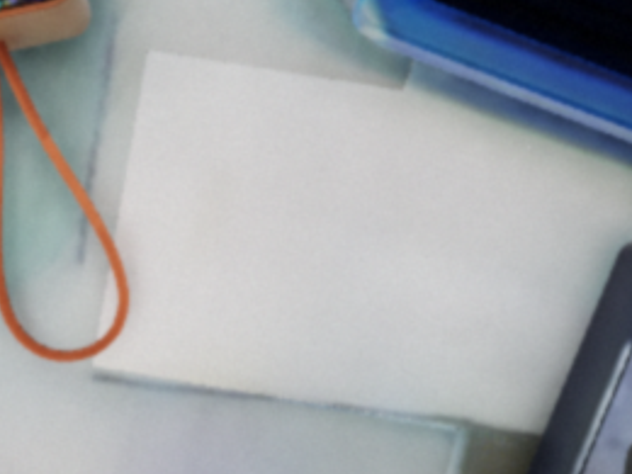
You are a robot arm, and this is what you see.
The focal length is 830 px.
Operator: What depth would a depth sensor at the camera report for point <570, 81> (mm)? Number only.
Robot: 241
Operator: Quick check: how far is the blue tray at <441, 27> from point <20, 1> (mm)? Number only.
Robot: 129
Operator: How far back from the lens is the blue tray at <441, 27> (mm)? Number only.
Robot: 235
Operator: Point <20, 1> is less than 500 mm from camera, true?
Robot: Yes
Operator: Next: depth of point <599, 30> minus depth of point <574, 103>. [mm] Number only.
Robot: 37
